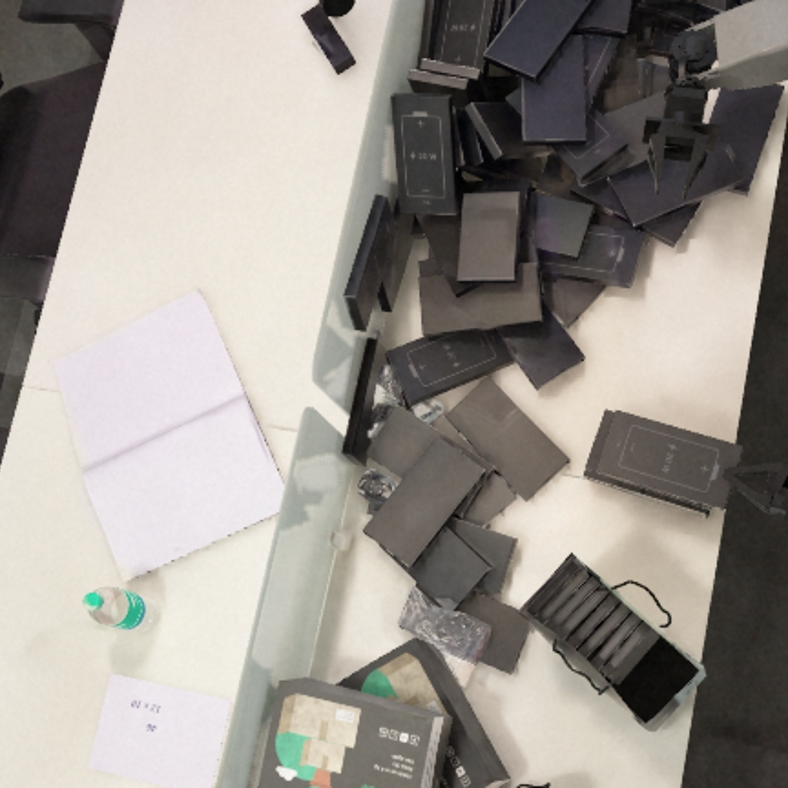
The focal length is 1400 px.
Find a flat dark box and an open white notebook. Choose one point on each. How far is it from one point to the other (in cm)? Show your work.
Flat dark box: at (642, 442), depth ≈ 201.9 cm
Open white notebook: at (157, 378), depth ≈ 237.3 cm
Offset in the image plane ≈ 75.5 cm
Depth offset = 237.3 − 201.9 = 35.4 cm
Total distance = √(offset in the image plane² + depth offset²) = √(75.5² + 35.4²) = 83.4 cm
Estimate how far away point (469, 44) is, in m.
2.226
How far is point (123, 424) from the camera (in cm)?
236.4
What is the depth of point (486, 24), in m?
2.213
